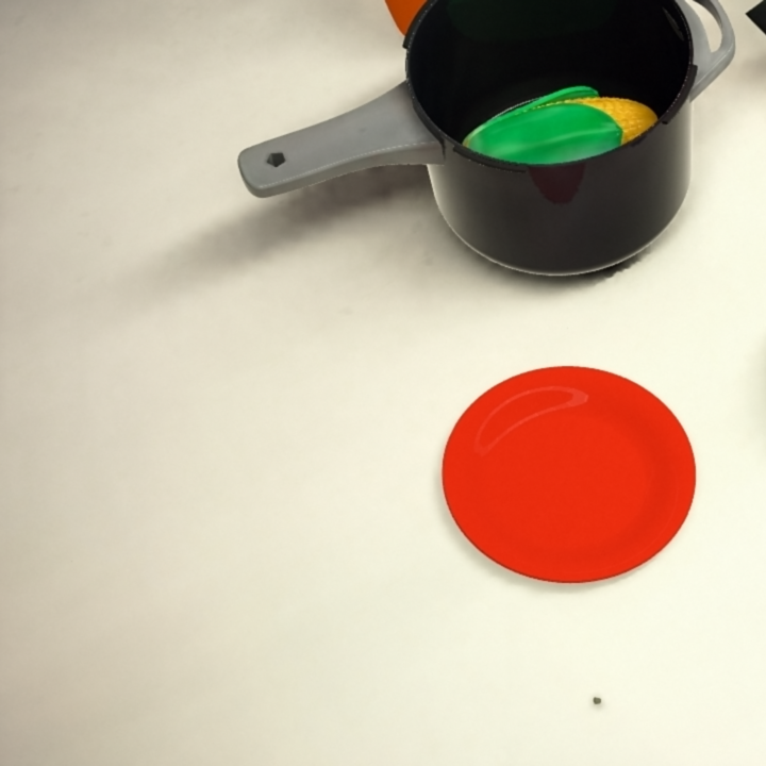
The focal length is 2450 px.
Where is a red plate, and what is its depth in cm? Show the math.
Position in the image: (579, 496)
Opposite edges: (441, 474), (695, 474)
Apparent size = 695 - 441 = 254 px
Actual size ~ 9.8 cm
Distance = focal length * actual size / apparent size = 2450 * 9.8 / 254 = 94.5 cm
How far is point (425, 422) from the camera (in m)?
0.97
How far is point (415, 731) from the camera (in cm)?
89.2
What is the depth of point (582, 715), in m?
0.90
